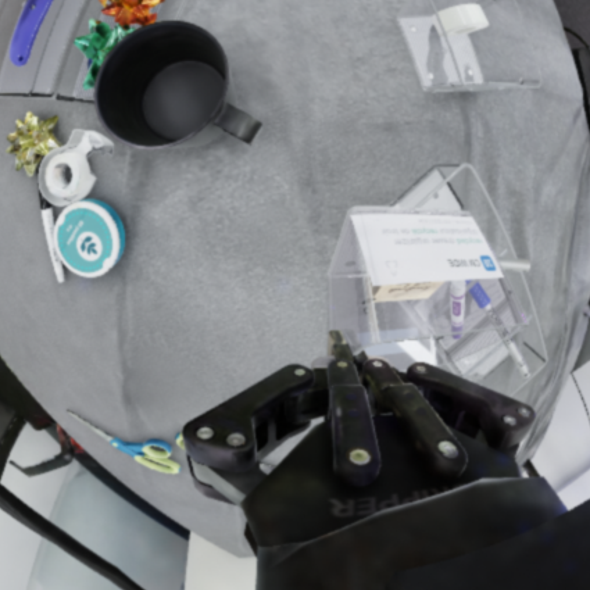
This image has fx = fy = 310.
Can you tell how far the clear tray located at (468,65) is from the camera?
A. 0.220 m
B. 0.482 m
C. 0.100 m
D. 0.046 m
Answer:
A
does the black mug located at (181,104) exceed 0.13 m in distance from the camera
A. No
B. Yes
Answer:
B
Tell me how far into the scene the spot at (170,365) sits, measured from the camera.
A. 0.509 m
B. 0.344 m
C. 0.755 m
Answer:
B
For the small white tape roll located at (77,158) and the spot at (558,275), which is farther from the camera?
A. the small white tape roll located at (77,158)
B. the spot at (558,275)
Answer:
B
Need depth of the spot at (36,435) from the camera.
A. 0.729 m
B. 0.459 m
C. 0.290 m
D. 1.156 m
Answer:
D
